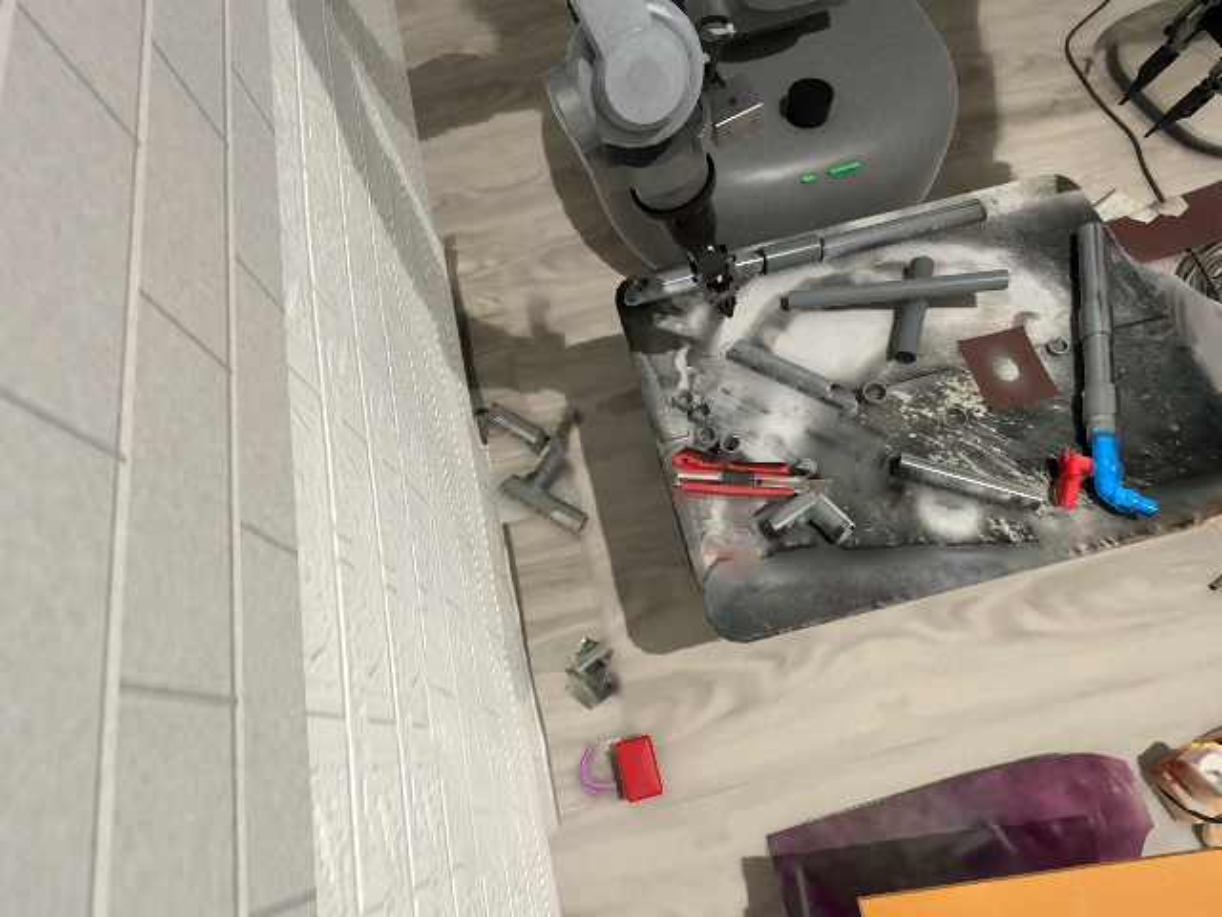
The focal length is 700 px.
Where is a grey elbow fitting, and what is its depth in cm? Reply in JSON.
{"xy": [806, 509], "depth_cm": 70.7}
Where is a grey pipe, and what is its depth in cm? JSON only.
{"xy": [1096, 341], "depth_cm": 75.5}
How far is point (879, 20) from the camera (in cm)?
101.3
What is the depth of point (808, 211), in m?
0.966
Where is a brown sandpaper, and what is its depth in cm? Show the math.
Pixel: (1033, 390)
Edge pixels: (991, 334), (1025, 403)
Size in pixels = √((1025 - 991)² + (403 - 334)²) = 77 px
Physical size ≈ 8.9 cm
Distance = focal length · physical size / size in pixels = 700 · 8.9 / 77 = 80.9 cm
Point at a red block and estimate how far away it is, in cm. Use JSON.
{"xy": [642, 786], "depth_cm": 84.5}
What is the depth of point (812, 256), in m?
0.834
